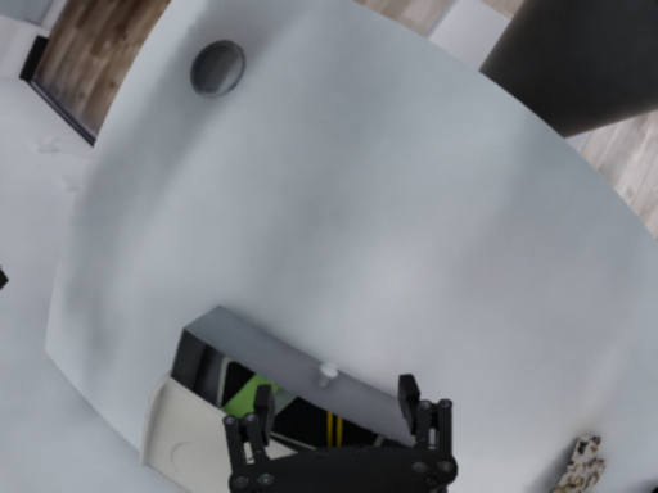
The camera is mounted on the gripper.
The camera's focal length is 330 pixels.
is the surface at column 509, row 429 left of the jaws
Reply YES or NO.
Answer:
NO.
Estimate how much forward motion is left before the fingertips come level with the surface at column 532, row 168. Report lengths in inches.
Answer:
About 3.3 inches, forward only.
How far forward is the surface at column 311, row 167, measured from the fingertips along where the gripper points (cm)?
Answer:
Estimated 12.5 centimetres.
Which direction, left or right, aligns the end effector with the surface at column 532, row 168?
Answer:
My answer: right.
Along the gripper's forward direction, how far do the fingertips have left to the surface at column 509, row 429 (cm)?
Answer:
Estimated 5.2 centimetres.
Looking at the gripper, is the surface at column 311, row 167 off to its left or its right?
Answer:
Hmm, left.
